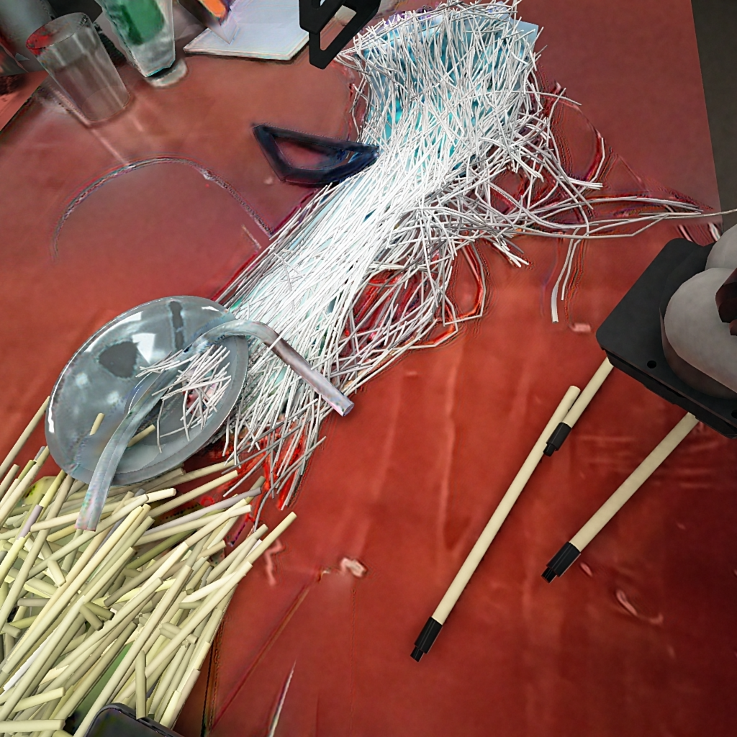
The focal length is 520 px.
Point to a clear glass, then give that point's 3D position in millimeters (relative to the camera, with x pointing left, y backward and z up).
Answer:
[57,47], at (397, -663, 409)

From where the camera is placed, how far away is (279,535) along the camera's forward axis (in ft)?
1.18

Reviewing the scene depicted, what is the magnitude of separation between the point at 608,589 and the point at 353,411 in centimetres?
20.4

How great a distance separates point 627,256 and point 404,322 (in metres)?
0.19

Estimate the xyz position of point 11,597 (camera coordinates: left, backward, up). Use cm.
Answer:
(23.0, -33.5, -14.7)

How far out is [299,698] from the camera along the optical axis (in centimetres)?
30.5

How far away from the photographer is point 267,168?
59.6 centimetres

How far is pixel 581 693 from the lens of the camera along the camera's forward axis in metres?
0.28

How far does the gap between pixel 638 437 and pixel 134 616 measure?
1.132 ft

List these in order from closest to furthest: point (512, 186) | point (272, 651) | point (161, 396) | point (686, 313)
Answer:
1. point (686, 313)
2. point (272, 651)
3. point (161, 396)
4. point (512, 186)

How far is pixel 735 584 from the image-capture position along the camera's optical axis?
11.30 inches

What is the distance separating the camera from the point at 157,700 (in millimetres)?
311

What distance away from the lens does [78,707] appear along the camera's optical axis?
1.055ft

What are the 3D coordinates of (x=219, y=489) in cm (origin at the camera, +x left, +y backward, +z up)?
(11.2, -39.0, -9.1)

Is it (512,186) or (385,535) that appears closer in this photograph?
(385,535)

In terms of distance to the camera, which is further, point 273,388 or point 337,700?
point 273,388

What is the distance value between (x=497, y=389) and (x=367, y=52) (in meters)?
0.51

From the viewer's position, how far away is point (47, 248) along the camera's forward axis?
607 millimetres

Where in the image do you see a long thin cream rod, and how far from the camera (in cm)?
[619,500], 29.3 cm
